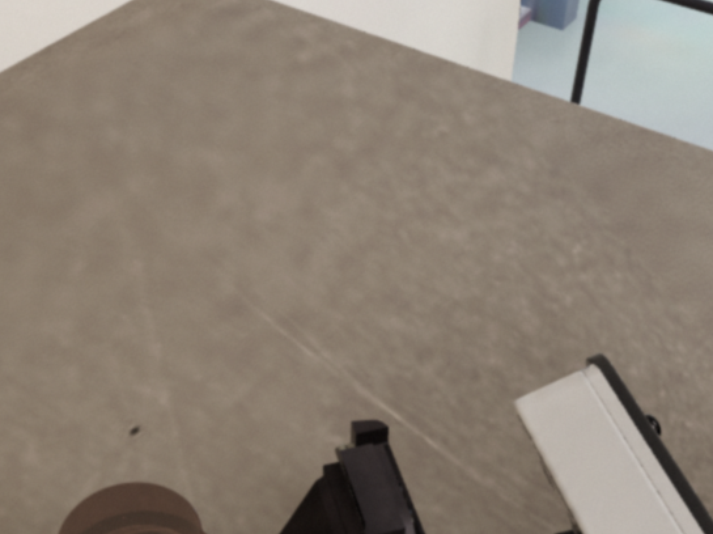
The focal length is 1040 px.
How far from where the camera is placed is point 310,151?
62.7cm

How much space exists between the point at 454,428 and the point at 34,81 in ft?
1.260

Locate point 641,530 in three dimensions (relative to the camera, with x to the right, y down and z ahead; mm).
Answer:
(52, 48, 188)

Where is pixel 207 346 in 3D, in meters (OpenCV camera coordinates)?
(-0.072, 0.038, 0.497)

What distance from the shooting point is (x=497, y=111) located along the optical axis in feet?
2.188

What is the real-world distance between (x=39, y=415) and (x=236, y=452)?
0.092m

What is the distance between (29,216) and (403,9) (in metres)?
0.662

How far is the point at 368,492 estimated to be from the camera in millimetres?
268

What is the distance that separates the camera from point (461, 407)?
473 mm

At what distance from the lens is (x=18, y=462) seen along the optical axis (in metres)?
0.438

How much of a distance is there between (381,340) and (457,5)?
0.824 metres

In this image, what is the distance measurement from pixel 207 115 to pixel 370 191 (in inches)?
4.98

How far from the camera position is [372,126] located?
65.0 centimetres

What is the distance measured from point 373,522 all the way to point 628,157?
42.4 cm

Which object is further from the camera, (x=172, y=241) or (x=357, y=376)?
(x=172, y=241)

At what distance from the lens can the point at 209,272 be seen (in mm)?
539

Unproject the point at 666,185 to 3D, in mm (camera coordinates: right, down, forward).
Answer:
(178, -46, 612)

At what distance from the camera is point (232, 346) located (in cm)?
49.8

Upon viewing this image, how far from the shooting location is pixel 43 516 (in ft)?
1.370

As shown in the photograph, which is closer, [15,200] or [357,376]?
[357,376]
